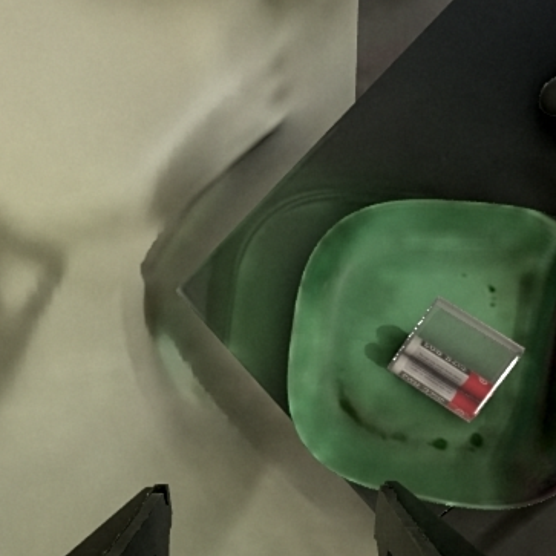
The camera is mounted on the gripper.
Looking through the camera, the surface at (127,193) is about 0.235 metres away.
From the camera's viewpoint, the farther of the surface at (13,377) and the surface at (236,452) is the surface at (236,452).
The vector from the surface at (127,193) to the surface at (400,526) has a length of 0.213 metres.
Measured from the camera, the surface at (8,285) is 0.175 metres away.
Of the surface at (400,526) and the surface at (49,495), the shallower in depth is the surface at (400,526).
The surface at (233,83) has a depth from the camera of 0.226 metres.
